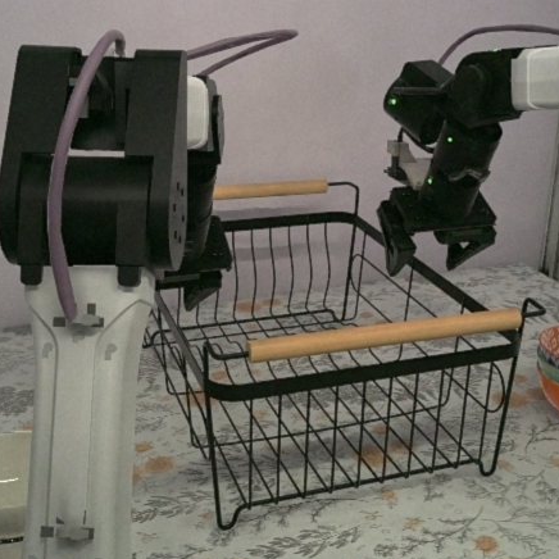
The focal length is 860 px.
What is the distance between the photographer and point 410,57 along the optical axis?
1.230 m

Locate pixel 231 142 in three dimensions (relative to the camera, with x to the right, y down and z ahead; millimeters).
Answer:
(-66, -188, 1177)

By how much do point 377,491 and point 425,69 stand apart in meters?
0.422

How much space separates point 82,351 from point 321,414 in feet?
1.853

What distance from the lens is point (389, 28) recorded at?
120.2 cm

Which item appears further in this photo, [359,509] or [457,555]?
[359,509]

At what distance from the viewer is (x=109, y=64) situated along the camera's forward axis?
1.601 feet

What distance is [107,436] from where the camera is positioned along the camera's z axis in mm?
434

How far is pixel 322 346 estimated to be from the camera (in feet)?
2.278

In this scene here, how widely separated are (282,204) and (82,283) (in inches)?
32.02

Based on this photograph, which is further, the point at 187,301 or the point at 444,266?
the point at 444,266

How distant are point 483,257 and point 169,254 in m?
1.037

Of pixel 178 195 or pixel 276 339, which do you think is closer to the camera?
pixel 178 195

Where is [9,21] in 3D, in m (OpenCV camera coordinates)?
(-0.323, -0.309, 1.020)

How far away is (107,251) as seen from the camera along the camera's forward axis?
45.1 centimetres

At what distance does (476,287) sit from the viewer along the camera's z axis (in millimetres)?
1329

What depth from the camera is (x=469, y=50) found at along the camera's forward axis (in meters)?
1.261
